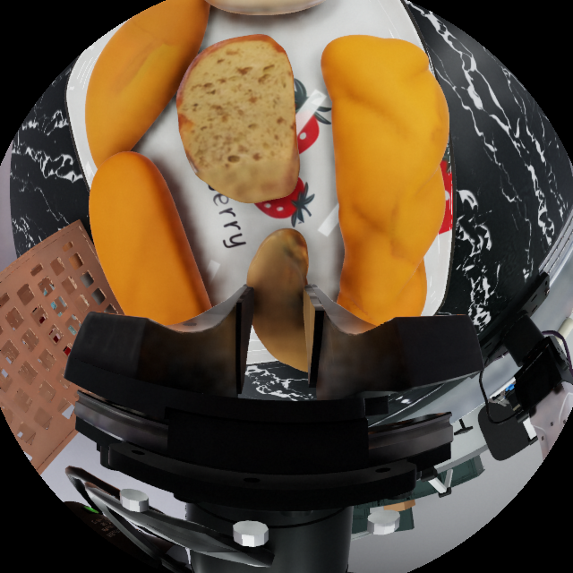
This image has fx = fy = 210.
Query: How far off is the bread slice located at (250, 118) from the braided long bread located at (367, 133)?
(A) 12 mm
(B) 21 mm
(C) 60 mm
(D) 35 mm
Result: C
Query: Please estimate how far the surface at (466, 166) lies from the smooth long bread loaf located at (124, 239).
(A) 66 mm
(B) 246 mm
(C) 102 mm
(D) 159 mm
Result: B
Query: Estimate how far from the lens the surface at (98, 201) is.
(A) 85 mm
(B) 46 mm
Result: A
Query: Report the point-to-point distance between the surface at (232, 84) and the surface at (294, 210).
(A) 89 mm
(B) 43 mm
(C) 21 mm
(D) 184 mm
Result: A
